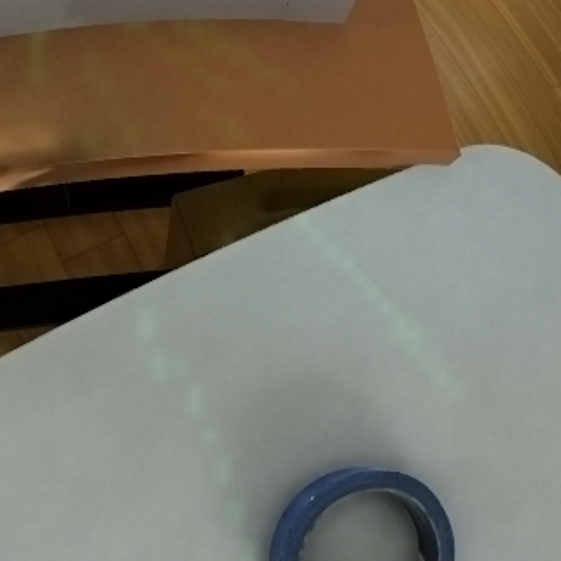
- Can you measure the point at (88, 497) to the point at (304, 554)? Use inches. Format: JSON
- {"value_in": 4.5}
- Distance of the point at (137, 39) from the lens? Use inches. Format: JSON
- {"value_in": 12.2}
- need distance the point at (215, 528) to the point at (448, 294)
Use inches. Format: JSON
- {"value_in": 7.2}
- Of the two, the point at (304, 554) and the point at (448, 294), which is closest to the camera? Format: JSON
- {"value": "point at (304, 554)"}
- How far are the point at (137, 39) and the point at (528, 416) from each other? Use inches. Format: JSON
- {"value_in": 12.2}
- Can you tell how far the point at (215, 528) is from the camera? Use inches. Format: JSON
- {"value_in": 10.8}
